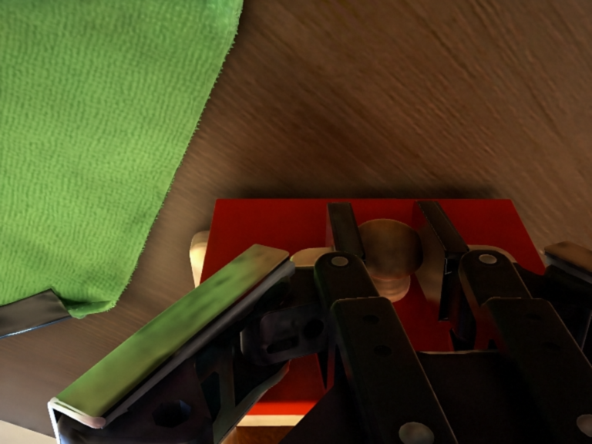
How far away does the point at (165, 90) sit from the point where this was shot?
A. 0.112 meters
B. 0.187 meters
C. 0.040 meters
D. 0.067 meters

B. 0.187 meters

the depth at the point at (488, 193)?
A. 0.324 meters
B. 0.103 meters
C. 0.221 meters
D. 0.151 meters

C. 0.221 meters

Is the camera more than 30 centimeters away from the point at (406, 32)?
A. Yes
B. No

B. No

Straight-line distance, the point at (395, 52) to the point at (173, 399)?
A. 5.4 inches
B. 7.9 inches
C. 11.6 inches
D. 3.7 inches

A. 5.4 inches

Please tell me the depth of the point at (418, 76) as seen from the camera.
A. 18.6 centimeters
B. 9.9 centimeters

A. 18.6 centimeters

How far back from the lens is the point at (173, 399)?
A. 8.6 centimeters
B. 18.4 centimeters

A. 8.6 centimeters

